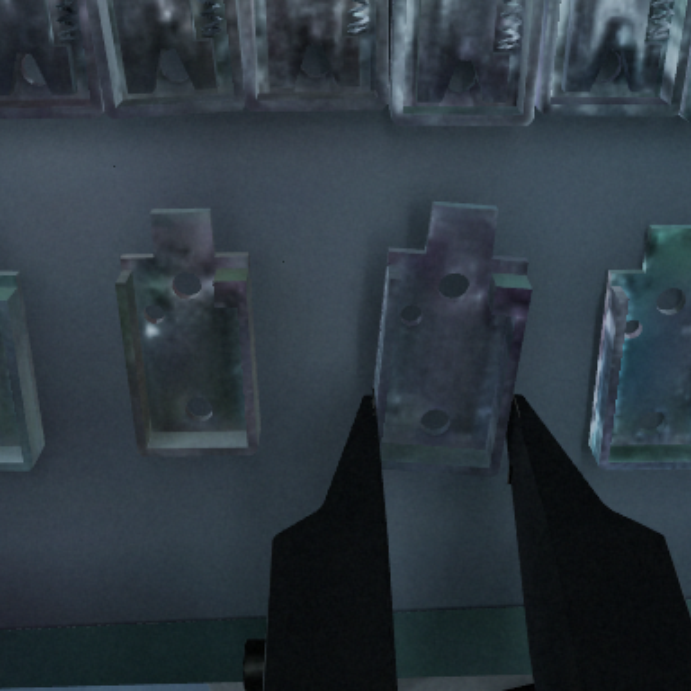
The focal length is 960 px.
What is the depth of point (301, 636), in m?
0.09
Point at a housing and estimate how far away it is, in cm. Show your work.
Pixel: (459, 353)
Edges: (438, 472), (467, 203)
Span in the image = √((467 - 438)² + (472 - 203)²) = 271 px
Real span ≈ 3.8 cm
Depth = focal length · real span / span in the image = 960 · 3.8 / 271 = 13.5 cm
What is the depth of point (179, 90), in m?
0.13
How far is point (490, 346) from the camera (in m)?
0.13
